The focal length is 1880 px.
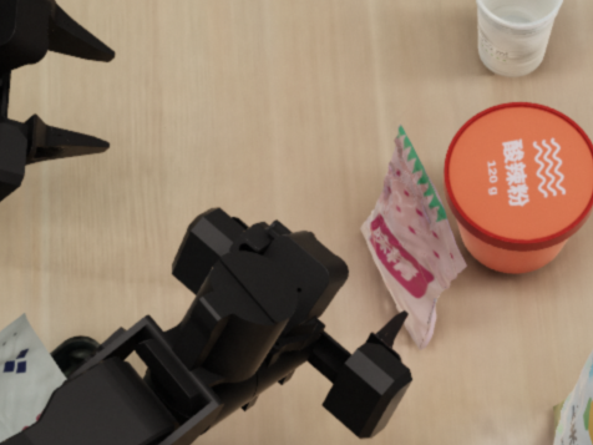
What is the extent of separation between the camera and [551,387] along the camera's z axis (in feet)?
4.805

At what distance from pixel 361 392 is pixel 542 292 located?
30.1 centimetres

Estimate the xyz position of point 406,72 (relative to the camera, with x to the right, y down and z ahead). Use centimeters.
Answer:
(9.3, -12.6, 157.8)

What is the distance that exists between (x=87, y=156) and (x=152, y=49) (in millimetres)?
112

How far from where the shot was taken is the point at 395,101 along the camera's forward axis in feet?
5.143

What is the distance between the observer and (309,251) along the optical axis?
121.4 centimetres

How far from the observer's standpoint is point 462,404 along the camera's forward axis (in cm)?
146.2

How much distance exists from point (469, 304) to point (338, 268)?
298mm

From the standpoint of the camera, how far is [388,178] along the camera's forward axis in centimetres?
136.5

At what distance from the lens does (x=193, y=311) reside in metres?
1.131

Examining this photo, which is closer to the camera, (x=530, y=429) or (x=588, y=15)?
(x=530, y=429)

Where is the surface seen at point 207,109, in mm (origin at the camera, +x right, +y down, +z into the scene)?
(-75, -95, 1572)

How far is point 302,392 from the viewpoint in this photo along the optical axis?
1.471 metres

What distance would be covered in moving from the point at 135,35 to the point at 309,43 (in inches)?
5.87

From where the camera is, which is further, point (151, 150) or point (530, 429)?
point (151, 150)

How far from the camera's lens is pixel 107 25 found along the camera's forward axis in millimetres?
1607

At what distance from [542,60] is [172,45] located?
0.313 meters

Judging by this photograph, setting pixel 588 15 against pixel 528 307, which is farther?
pixel 588 15

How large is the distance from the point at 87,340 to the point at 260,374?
272 mm

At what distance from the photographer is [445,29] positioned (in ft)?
5.225

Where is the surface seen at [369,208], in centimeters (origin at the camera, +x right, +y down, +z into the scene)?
(5.9, -1.1, 153.0)
